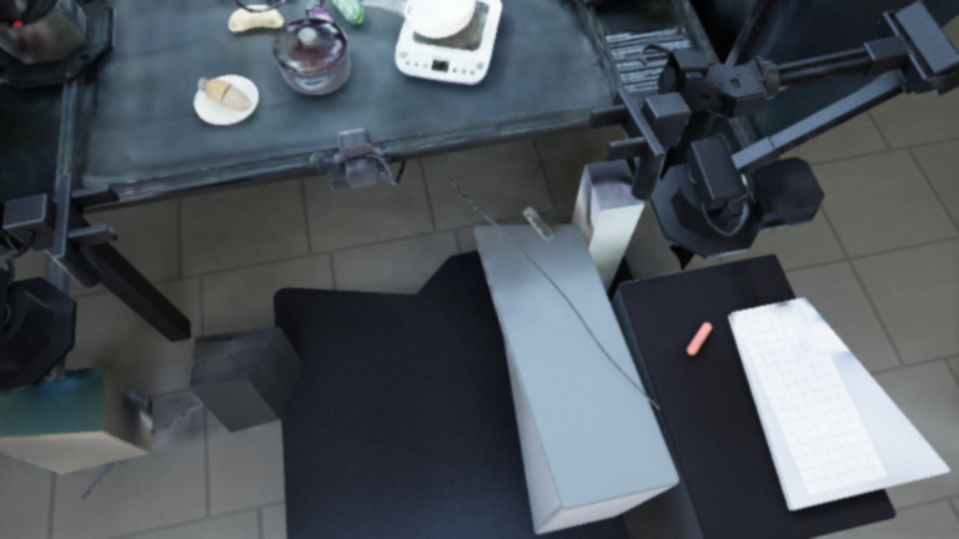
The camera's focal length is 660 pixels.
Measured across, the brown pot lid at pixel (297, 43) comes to 0.11 meters.
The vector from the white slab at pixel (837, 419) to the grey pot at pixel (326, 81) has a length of 0.98 meters.
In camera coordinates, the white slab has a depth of 1.07 meters.
